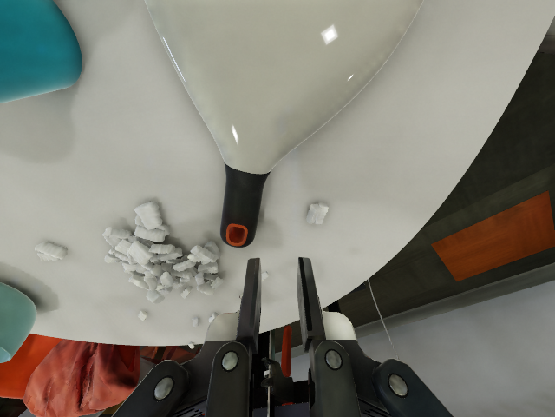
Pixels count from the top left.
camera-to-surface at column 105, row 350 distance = 0.621 metres
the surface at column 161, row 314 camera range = 0.343 metres
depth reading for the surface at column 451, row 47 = 0.124 metres
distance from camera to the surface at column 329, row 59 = 0.101 metres
